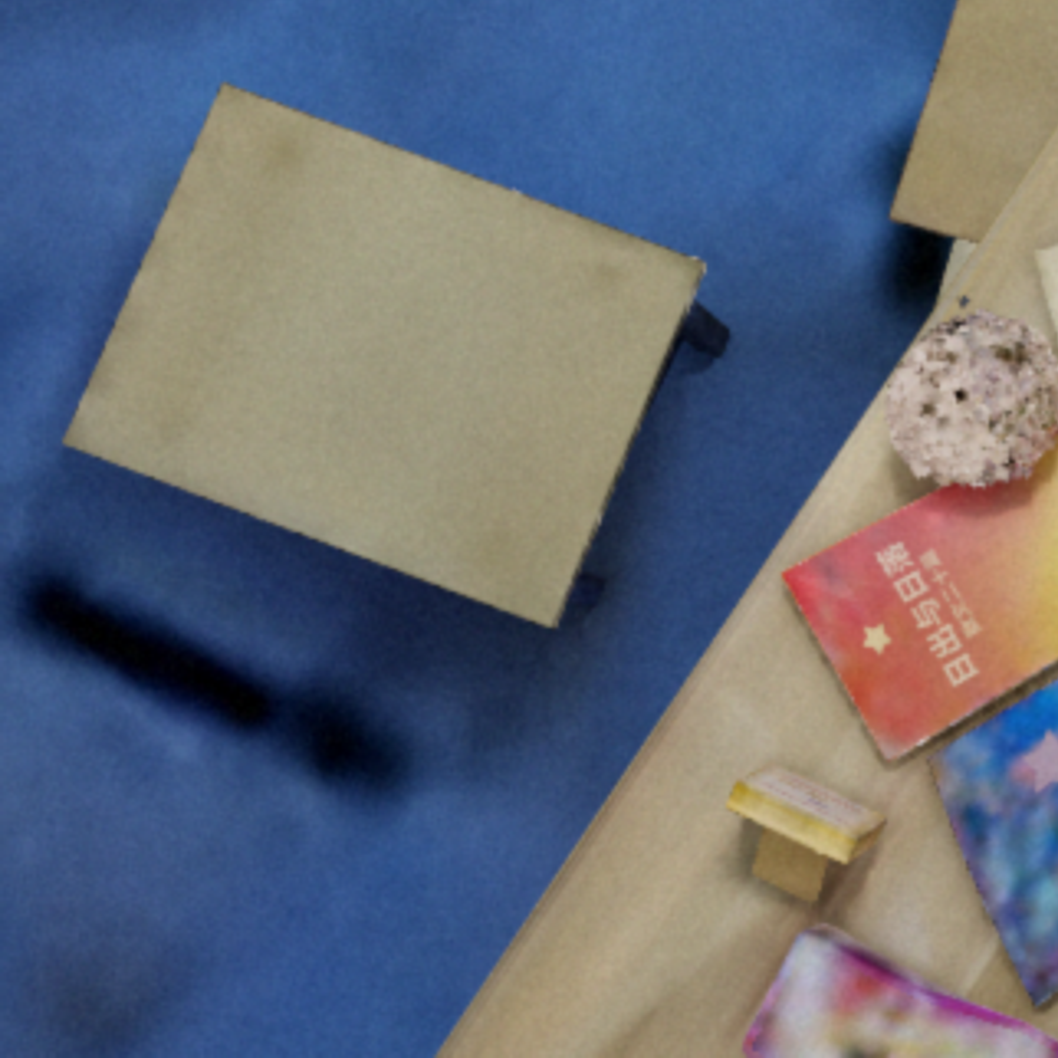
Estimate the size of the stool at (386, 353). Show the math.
Real span ≈ 40.2 cm
Endpoints: (141, 261), (631, 446)
Span in the image = √((631 − 141)² + (446 − 261)²) = 524 px
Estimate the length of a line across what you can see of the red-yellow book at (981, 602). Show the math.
Real span ≈ 14.9 cm
Endpoints: (919, 499), (1027, 679)
Span in the image = √((1027 − 919)² + (679 − 499)²) = 210 px
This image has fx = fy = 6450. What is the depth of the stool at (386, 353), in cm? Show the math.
Depth = focal length × real span / span in the image = 6450 × 40.2 / 524 = 494.8 cm
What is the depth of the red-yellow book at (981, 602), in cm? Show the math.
Depth = focal length × real span / span in the image = 6450 × 14.9 / 210 = 457.6 cm
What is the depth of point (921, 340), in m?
4.485
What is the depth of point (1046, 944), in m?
4.537
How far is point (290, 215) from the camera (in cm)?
491.8
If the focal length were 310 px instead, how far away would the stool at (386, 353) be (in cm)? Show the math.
Depth = focal length × real span / span in the image = 310 × 40.2 / 524 = 23.8 cm
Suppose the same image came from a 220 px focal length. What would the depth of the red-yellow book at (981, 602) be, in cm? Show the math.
Depth = focal length × real span / span in the image = 220 × 14.9 / 210 = 15.6 cm
